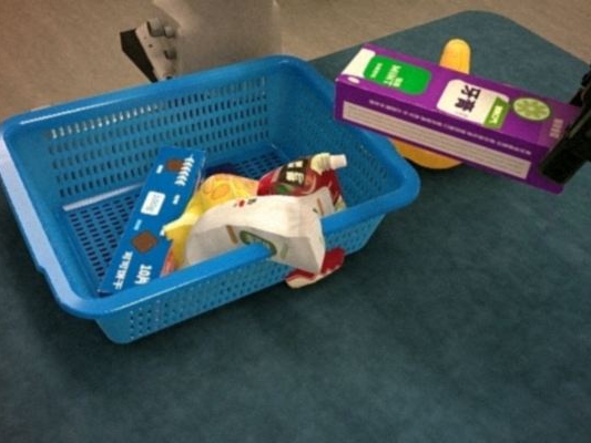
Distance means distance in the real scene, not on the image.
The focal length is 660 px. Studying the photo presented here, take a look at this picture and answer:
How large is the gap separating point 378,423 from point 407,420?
2.6 cm

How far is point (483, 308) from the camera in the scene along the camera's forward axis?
668mm

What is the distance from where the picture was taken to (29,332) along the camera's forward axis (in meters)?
0.608

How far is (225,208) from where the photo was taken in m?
0.594

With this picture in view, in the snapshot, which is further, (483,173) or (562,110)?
(483,173)

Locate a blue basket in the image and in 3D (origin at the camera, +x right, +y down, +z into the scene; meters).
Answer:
[30,201], at (-0.227, -0.018, 0.576)

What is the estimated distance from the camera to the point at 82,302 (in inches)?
19.92

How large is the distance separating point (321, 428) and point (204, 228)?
0.200 m

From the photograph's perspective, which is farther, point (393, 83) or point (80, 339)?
point (80, 339)

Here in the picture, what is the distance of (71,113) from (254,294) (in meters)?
0.256

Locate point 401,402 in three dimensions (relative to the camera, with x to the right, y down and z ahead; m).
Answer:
(0.095, 0.161, 0.586)

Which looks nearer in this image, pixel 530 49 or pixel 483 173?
pixel 483 173

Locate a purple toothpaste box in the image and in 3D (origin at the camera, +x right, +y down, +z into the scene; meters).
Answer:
[487, 122], at (0.132, -0.068, 0.453)

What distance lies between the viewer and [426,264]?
2.311ft

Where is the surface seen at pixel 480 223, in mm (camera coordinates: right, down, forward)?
(212, 2, 755)

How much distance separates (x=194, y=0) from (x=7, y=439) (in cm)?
50.6

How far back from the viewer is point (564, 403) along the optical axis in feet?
1.961

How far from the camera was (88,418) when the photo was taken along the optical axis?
55.5 cm

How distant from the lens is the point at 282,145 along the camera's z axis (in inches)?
31.96
